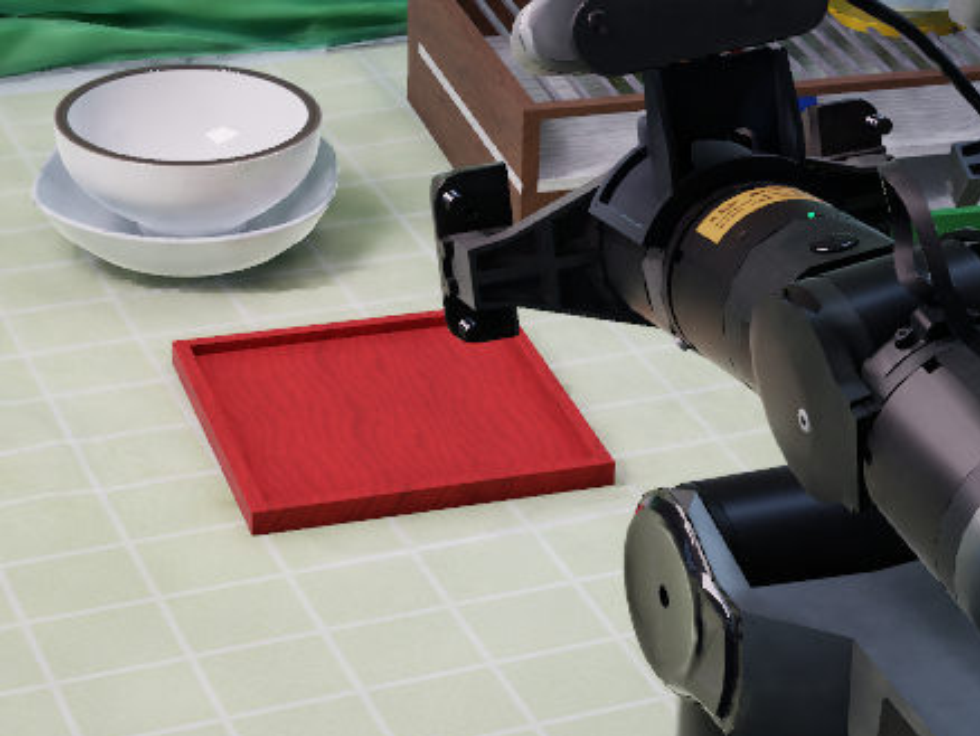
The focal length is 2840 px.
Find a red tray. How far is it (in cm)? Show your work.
Pixel: (388, 441)
Opposite edges: (208, 439), (563, 389)
Size in the image = √((563 − 208)² + (439 − 389)²) = 359 px
Physical size ≈ 14.2 cm
Distance from the camera = focal length × physical size / size in the image = 2840 × 14.2 / 359 = 112.3 cm
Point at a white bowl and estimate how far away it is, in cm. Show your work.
Pixel: (193, 137)
Opposite edges: (58, 151), (317, 151)
Size in the image = 317 − 58 = 259 px
Physical size ≈ 10.8 cm
Distance from the camera = focal length × physical size / size in the image = 2840 × 10.8 / 259 = 118.4 cm
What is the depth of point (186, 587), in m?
1.002
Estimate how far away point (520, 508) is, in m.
1.063
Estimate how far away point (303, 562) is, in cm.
102.1
